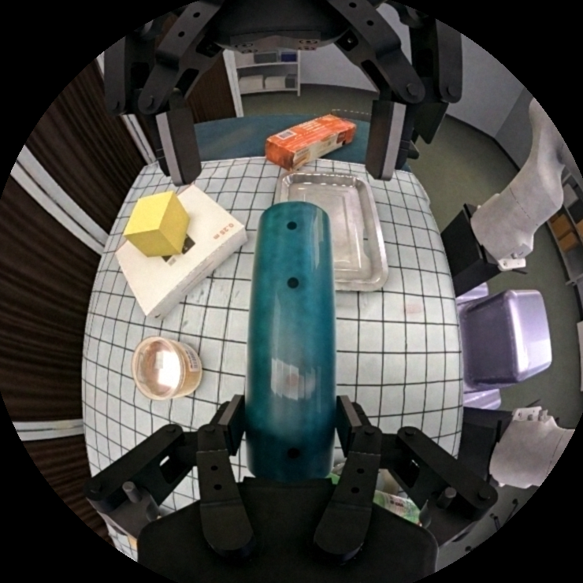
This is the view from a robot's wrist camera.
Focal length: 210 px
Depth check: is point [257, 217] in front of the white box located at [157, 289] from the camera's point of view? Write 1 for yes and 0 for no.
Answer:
0
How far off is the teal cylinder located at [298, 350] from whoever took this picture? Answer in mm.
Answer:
About 99 millimeters from the camera.
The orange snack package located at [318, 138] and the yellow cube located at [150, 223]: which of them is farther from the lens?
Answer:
The orange snack package lies farther out.
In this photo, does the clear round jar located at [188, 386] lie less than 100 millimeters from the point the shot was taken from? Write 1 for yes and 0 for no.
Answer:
0
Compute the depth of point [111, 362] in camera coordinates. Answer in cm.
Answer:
Somewhere near 27.1 centimeters.
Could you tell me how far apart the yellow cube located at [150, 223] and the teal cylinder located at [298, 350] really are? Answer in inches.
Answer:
10.3 inches
